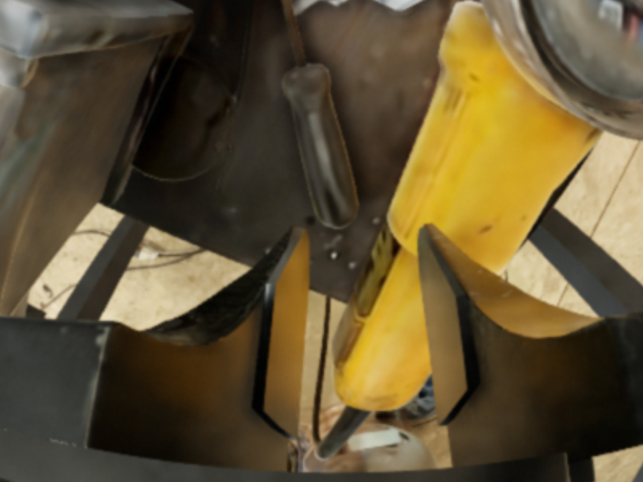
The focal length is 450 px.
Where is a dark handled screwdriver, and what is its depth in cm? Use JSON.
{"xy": [337, 182], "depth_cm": 19.9}
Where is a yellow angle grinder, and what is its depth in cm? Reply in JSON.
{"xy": [589, 7], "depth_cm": 10.7}
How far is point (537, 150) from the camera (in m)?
0.154
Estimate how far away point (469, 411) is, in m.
0.090
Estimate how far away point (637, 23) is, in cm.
11.3
